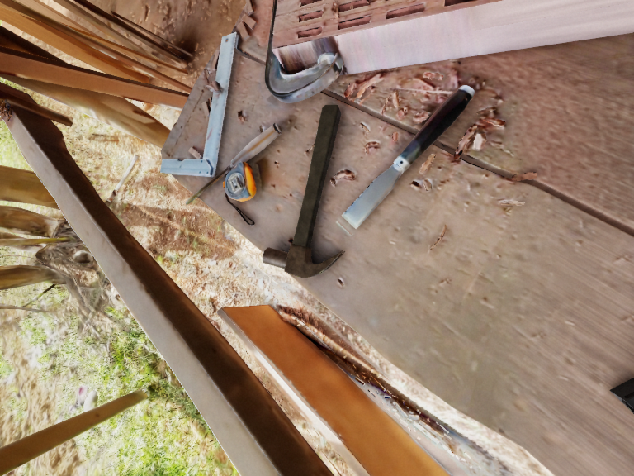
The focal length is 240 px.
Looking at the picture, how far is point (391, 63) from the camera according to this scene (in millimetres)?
368

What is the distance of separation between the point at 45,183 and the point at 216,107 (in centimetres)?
42.8

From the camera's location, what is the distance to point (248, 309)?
1.062 metres

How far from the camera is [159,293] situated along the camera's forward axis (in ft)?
1.315

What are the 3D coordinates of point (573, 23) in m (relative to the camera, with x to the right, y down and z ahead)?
(0.298, -0.249, 0.276)

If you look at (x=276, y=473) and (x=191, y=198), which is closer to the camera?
(x=276, y=473)

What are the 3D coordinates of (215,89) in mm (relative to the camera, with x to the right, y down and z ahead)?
(-208, -304, 487)

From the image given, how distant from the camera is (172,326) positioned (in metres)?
0.366

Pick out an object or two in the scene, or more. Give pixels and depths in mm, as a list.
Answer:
- black handled wide chisel (444,112): 325 mm
- silver steel try square (201,168): 491 mm
- tape measure (241,177): 427 mm
- orange wooden plank (271,344): 916 mm
- brown handled file (270,132): 428 mm

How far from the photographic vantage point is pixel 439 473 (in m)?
0.826

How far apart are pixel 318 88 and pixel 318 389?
879 mm

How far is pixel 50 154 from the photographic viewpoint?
1.830 ft

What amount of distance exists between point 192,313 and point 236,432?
0.193m

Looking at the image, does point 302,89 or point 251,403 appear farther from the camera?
point 302,89

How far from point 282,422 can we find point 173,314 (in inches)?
9.26

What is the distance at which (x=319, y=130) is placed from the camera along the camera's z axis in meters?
0.391

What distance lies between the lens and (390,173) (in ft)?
1.168

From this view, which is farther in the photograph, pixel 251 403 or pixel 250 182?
pixel 250 182
